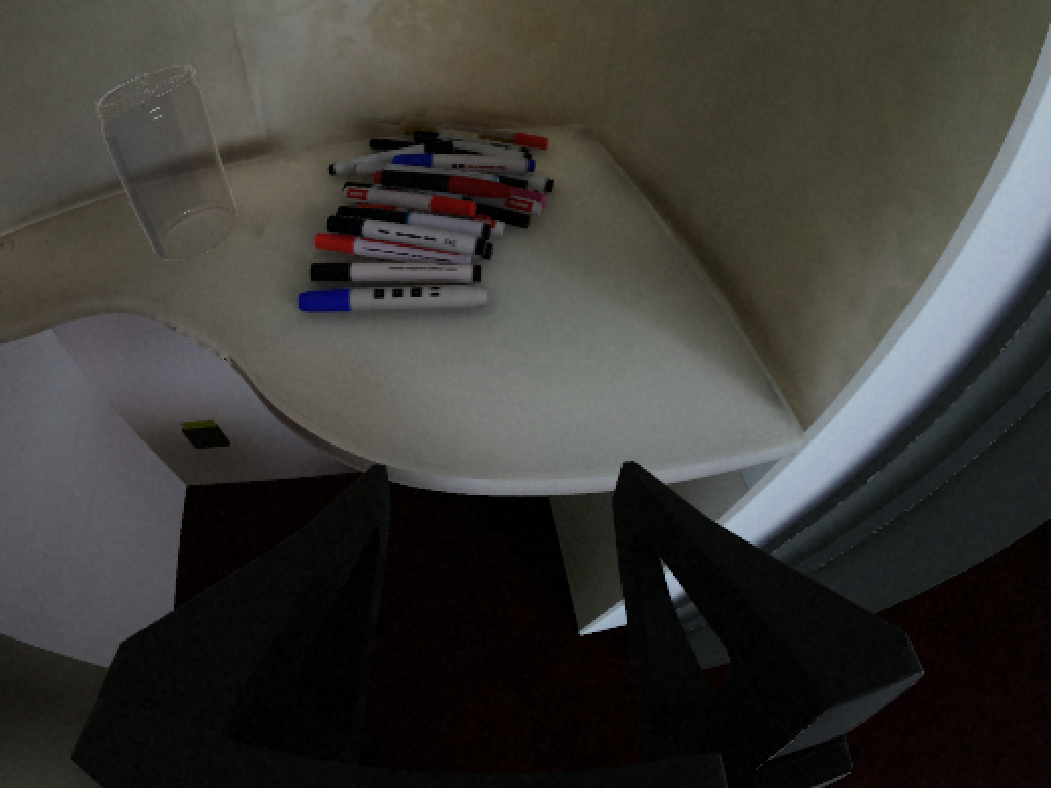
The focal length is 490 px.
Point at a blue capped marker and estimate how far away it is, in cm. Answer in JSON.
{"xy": [441, 291], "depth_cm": 35.7}
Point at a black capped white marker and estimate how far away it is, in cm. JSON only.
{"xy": [451, 269], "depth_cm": 37.6}
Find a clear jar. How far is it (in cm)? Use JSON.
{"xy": [162, 128], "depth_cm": 31.4}
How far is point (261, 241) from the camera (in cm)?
43.0
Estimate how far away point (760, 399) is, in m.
0.318
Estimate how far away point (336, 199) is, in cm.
47.1
